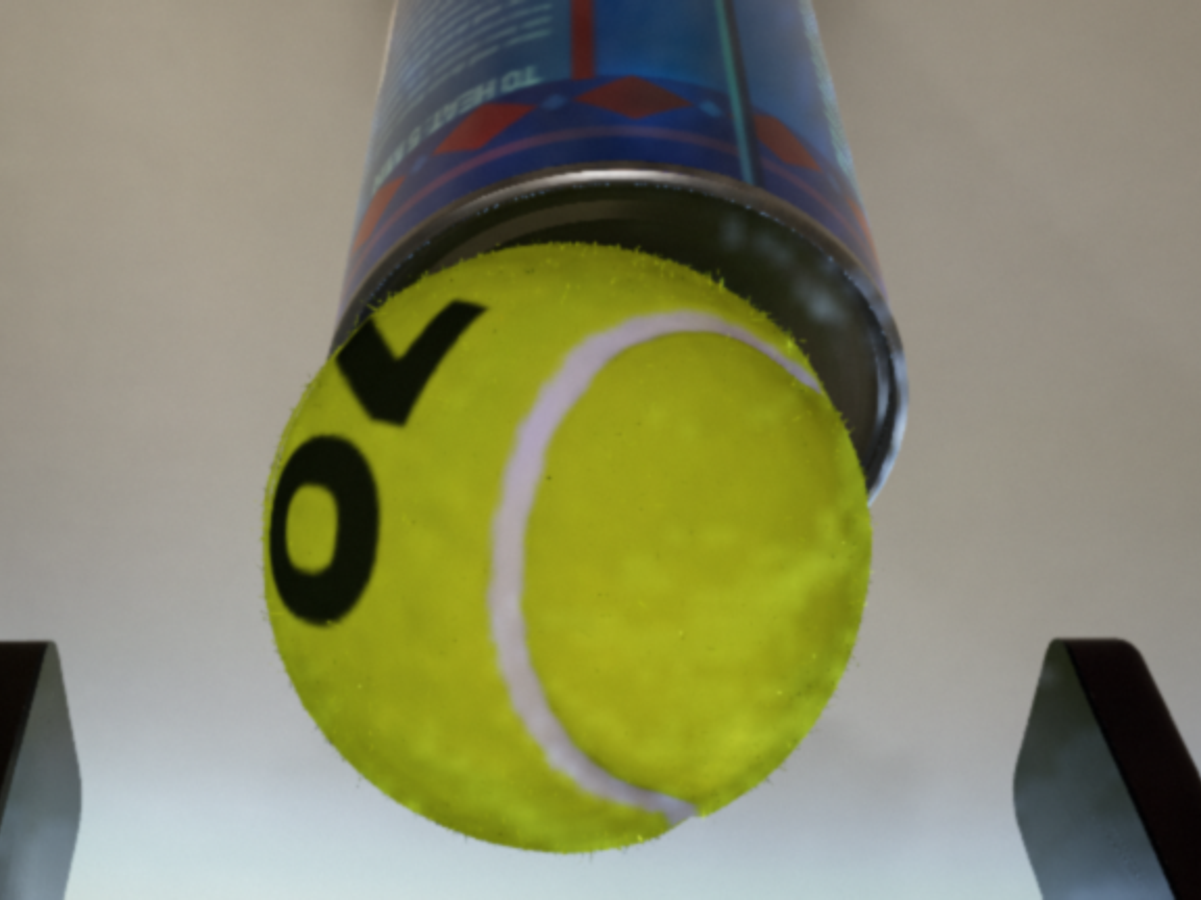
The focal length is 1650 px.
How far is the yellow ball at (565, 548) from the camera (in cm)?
16.8
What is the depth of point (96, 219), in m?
0.33
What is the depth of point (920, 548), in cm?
37.6
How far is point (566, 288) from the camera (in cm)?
16.4
